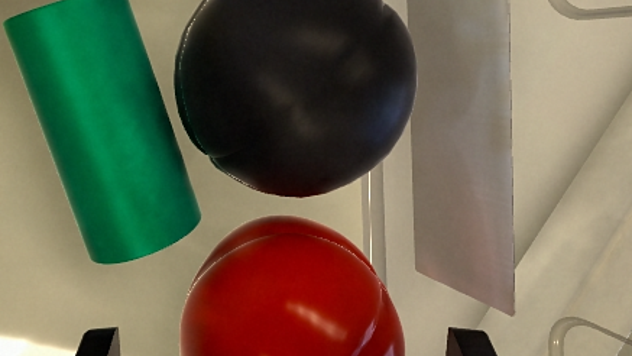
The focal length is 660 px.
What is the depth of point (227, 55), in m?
0.136
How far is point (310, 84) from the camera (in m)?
0.133
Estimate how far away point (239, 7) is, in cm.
13.8
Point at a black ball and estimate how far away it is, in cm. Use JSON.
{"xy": [275, 45], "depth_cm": 13.3}
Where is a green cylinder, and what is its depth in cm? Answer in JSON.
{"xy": [138, 171], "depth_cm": 14.9}
